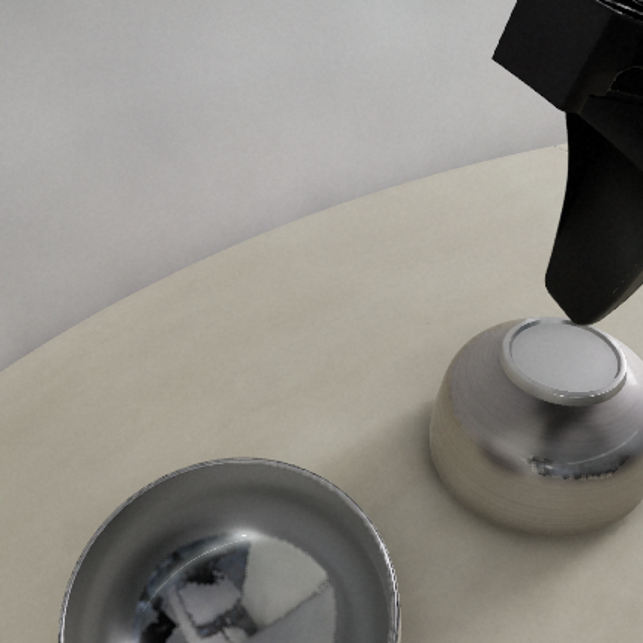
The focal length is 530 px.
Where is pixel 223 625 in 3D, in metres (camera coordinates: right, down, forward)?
(-0.053, 0.134, 0.218)

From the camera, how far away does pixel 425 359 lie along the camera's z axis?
1.177 feet

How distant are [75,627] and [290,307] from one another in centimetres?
29.6

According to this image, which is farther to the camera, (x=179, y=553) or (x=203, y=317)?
(x=203, y=317)

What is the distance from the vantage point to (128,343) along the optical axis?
0.43 m

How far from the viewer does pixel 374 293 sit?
0.43 metres

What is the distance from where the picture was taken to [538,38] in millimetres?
76

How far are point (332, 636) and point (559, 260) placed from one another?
0.576 ft

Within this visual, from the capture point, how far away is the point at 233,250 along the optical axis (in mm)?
534

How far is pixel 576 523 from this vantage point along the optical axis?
8.85 inches

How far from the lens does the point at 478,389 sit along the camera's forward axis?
252 millimetres

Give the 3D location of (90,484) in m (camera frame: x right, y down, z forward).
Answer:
(-0.154, 0.093, 0.317)

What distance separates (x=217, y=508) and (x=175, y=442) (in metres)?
0.11

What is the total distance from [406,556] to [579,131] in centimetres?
20.6

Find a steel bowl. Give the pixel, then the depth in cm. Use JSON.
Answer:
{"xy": [203, 640], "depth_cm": 21.2}

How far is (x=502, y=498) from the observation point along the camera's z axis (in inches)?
9.26
